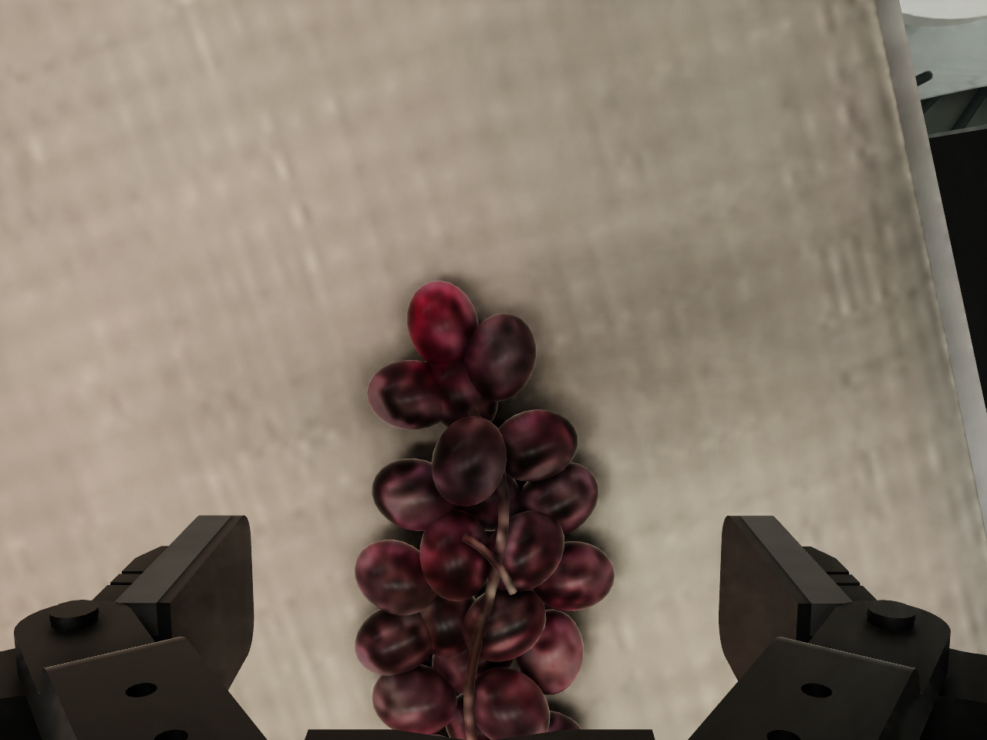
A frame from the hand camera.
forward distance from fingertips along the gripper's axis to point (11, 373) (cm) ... 9.6
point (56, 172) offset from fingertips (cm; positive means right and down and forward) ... [-10.4, -6.5, 9.6]
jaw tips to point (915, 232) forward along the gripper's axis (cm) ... 9.6
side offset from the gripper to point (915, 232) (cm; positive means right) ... 10.4
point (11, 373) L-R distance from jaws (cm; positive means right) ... -11.9
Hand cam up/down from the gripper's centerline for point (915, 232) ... up
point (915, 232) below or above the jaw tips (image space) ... above
